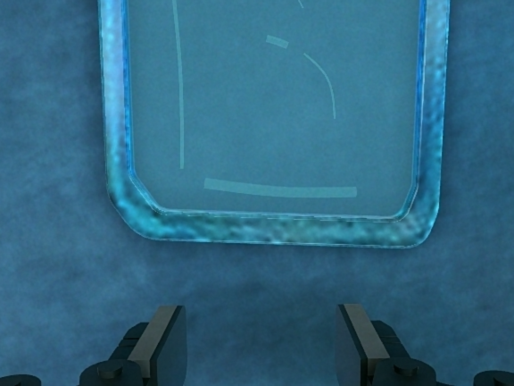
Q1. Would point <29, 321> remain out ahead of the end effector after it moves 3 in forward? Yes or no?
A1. No

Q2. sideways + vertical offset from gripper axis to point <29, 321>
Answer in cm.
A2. 8.6 left, 1.1 down

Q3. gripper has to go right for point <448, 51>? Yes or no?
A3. Yes

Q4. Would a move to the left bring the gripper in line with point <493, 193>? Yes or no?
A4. No

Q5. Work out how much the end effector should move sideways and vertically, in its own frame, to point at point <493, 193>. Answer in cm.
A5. 8.3 right, 3.6 up

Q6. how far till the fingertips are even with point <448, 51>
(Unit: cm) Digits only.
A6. 4.4

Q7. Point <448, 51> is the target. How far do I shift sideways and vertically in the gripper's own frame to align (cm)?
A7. 6.4 right, 8.6 up

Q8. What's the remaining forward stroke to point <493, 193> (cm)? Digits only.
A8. 4.4

